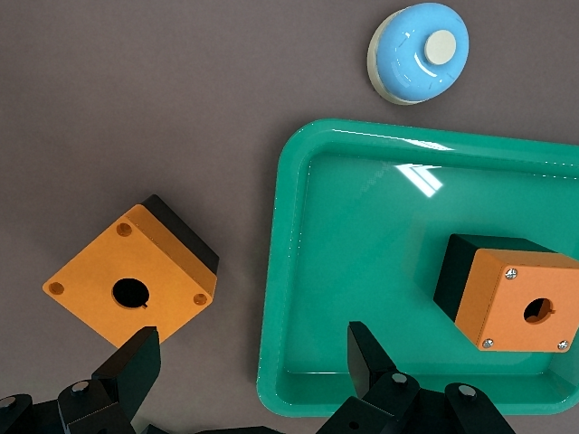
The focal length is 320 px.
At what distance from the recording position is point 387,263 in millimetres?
290

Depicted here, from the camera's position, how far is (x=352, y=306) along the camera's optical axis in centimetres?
29.9

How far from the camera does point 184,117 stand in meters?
0.237

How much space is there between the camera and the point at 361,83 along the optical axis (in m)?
0.244

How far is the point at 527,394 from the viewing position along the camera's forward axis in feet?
1.092

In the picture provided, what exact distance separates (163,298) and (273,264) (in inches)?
3.22

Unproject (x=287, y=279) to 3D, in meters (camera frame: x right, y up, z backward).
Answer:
(-0.002, -0.049, -0.254)

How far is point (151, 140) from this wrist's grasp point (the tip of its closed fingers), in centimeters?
16.3

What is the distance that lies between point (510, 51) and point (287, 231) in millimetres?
220

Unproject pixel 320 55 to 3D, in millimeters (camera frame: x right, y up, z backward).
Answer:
(23, 117, -235)

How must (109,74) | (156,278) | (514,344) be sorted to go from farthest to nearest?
(514,344) → (109,74) → (156,278)

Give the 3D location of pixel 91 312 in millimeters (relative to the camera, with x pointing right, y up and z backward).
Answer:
(-127, -61, -205)

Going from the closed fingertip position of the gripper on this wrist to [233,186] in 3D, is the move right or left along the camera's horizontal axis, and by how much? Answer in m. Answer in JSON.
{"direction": "left", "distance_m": 0.028}

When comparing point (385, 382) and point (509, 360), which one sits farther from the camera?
point (509, 360)

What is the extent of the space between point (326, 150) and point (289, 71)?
0.063 metres

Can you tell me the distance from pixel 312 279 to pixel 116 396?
193mm

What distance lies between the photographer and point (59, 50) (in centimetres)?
21.5

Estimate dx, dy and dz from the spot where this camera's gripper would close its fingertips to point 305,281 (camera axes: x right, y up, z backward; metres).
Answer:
(0.031, 0.001, -0.123)

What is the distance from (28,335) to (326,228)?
0.894 ft

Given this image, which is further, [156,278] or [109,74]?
[109,74]

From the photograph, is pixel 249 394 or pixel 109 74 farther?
pixel 249 394

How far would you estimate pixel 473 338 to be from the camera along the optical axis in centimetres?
24.9

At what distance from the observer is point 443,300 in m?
0.289

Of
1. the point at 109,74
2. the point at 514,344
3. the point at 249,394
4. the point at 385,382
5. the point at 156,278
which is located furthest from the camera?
the point at 249,394

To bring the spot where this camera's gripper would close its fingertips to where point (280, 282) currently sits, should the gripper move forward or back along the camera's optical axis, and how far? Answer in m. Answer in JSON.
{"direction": "forward", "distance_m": 0.090}

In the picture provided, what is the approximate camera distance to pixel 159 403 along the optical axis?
1.024 ft

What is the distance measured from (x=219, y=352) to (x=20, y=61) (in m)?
0.273
